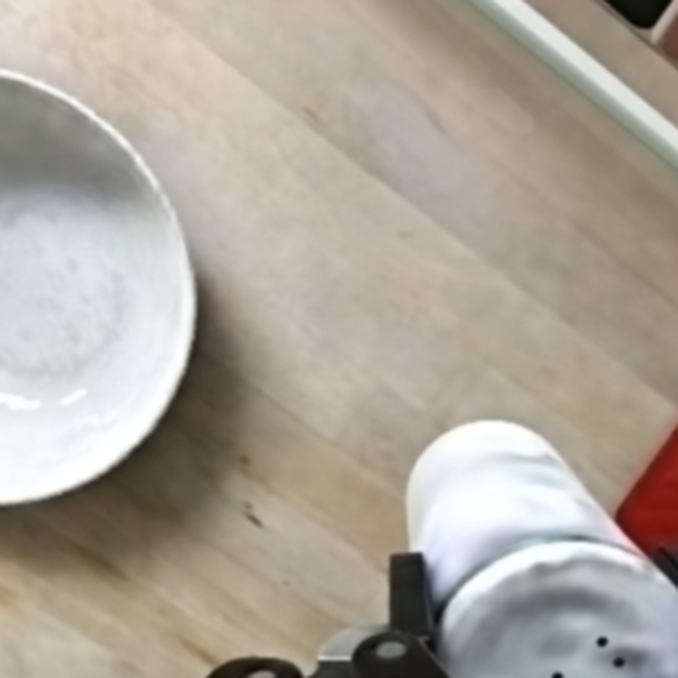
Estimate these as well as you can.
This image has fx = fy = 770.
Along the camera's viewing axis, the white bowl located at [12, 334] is 32.4 cm out.
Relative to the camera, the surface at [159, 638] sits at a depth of 34.2 cm.
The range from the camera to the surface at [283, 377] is 32.8 cm.
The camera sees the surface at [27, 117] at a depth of 29.4 cm.
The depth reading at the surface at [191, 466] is 33.4 cm.
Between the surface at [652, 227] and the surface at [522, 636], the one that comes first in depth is the surface at [522, 636].
